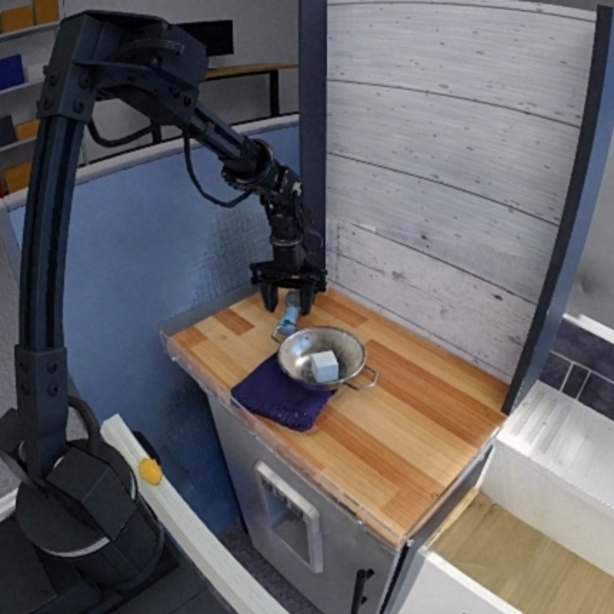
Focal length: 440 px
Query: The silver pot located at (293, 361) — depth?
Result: 49.8 centimeters.
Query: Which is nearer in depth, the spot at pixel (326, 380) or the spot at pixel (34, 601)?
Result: The spot at pixel (34, 601).
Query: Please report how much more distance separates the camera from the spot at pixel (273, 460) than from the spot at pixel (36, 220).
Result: 30.3 centimeters.
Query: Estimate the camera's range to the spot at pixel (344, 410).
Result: 46.1 centimeters.
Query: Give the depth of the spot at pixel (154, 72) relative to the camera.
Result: 20.8 centimeters.
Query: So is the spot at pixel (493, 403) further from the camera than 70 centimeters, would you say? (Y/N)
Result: N.
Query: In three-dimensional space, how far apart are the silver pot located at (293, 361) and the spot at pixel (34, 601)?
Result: 36.1 centimeters.
